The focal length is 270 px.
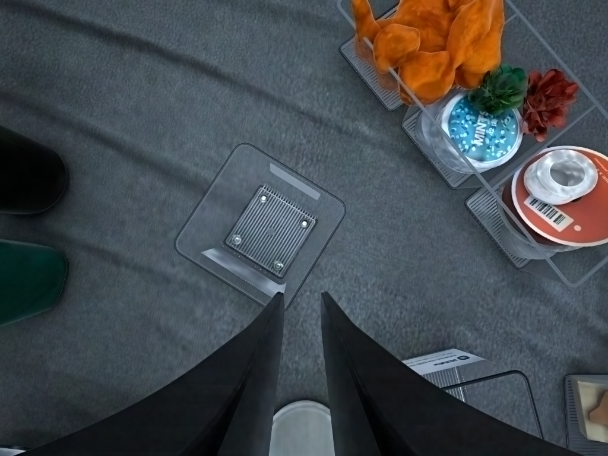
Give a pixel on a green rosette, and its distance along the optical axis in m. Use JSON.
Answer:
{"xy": [511, 95], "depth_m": 0.246}

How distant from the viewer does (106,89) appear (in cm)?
29.5

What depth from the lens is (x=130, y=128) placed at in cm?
29.2

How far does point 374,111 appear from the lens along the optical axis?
30.0 cm

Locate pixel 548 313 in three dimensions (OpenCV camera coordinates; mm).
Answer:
(263, 92, 290)

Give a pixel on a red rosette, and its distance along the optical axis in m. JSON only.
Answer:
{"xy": [536, 103], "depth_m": 0.247}

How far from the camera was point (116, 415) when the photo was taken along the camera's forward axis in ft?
0.126

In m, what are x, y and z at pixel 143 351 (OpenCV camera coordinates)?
(-0.166, 0.128, 0.277)

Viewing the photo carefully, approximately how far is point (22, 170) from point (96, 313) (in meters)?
0.149

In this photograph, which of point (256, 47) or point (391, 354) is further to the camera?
point (256, 47)

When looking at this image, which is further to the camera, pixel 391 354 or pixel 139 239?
pixel 139 239

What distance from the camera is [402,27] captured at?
0.232m

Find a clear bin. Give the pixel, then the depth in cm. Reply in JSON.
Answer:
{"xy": [277, 233], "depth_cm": 28.4}

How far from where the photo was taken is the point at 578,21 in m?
0.312

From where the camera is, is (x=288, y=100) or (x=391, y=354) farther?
(x=288, y=100)

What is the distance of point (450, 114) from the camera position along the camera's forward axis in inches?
10.07

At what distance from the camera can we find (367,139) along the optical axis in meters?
0.297

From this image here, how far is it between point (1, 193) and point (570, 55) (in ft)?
1.943

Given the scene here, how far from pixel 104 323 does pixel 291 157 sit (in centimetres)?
26.2

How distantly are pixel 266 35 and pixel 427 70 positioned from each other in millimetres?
182
